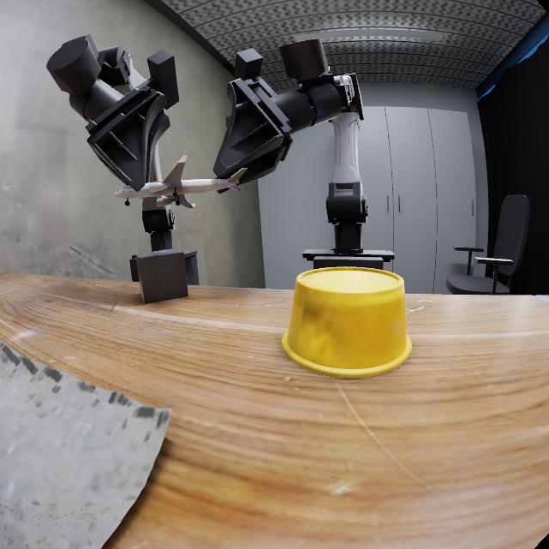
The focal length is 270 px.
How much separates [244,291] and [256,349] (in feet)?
0.47

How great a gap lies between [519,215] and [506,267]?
367 millimetres

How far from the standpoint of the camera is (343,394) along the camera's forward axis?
4.74 inches

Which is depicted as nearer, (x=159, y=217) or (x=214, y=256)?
(x=159, y=217)

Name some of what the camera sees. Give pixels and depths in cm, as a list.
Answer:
- yellow cup (325, 336): 14.0 cm
- dark grey cube (158, 286): 27.5 cm

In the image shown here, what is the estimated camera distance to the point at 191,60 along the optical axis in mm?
1478

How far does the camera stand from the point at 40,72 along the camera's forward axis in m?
0.53

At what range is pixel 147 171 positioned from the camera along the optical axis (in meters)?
0.26

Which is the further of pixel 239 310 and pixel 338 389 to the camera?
pixel 239 310

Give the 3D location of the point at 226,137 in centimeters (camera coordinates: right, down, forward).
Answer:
(-5.0, -14.7, 25.7)

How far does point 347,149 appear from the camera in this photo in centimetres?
51.9

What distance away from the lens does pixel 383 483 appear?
66 mm

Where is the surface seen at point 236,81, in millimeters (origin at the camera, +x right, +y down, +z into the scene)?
(-41, -222, 250)

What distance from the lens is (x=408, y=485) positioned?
0.06 metres

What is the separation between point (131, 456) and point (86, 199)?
1.17m

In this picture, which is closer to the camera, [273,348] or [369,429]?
[369,429]

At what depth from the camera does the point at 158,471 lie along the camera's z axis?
0.238 feet

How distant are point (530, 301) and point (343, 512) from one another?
31.0cm
